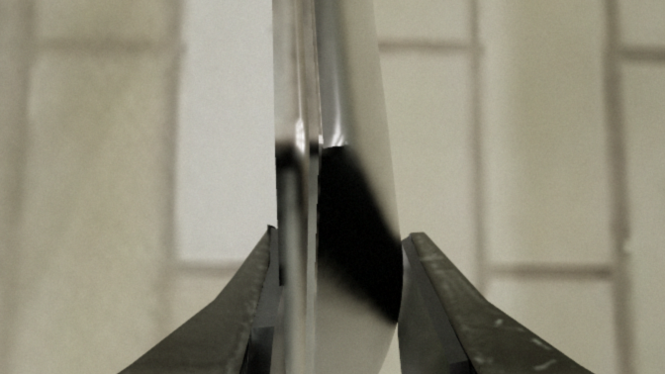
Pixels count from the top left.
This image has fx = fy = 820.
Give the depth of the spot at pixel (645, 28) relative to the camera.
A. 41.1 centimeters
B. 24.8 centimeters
A
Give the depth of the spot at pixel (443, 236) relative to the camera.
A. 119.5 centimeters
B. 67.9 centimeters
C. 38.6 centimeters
C
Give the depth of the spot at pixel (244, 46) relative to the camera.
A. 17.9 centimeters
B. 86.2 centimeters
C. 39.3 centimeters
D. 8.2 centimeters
C
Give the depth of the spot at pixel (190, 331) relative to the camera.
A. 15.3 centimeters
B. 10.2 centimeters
B
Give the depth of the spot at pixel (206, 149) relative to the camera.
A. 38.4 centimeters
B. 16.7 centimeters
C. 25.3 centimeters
A
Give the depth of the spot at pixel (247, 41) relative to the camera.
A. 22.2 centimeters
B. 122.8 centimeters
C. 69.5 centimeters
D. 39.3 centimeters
D
